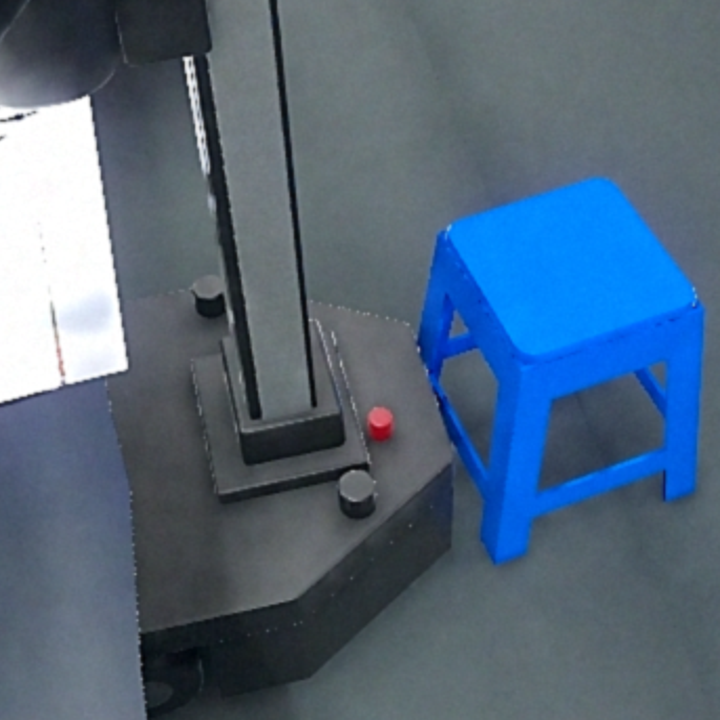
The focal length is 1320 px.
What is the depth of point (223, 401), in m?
1.927
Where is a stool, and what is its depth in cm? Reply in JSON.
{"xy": [561, 309], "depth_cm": 183.8}
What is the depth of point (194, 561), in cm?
178.9
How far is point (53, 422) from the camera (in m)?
1.392
